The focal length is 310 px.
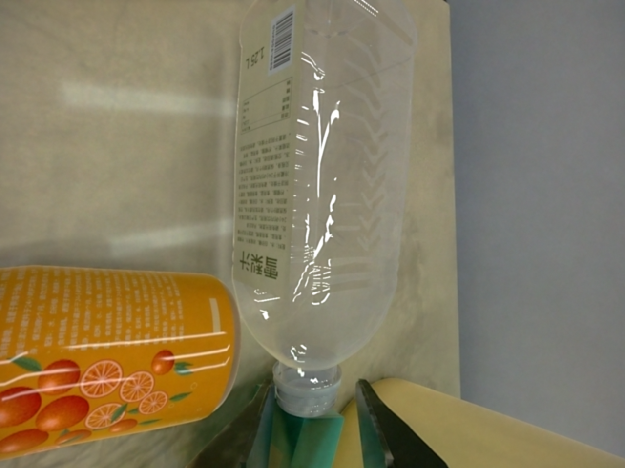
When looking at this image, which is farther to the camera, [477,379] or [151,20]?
[477,379]

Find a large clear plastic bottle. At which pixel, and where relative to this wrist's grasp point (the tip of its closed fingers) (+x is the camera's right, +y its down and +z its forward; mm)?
[327, 155], offset (4, -137, -60)

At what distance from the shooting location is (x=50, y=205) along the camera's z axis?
129 mm

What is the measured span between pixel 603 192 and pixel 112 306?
46.2 centimetres

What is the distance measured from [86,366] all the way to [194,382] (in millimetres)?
34

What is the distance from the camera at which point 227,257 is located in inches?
7.40

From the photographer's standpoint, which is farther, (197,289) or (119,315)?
(197,289)

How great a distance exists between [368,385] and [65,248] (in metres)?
0.17

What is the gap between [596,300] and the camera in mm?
363

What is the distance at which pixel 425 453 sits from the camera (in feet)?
0.41

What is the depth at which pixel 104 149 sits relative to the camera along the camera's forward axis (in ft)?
0.47

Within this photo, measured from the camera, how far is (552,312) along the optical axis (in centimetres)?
39.7

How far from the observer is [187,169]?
168 millimetres

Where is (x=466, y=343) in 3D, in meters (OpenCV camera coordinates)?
(0.245, 0.175, 0.488)

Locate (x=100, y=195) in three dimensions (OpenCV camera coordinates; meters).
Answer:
(-0.098, -0.018, 0.141)

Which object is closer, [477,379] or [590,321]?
[590,321]

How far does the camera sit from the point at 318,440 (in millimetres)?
181

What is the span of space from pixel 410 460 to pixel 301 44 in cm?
17.8
